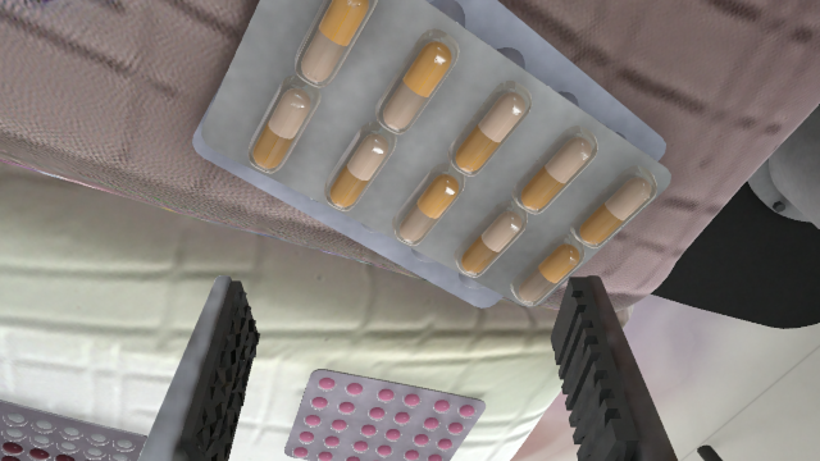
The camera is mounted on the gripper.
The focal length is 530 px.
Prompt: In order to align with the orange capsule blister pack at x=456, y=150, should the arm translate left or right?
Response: right

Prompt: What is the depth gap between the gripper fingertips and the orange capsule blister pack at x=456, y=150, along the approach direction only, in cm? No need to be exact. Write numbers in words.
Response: two centimetres

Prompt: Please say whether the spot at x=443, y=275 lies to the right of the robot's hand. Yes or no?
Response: yes

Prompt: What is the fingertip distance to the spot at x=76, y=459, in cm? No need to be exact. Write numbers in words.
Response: nineteen centimetres

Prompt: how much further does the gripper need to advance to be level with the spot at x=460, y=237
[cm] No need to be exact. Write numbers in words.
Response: two centimetres

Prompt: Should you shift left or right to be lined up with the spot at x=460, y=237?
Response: right

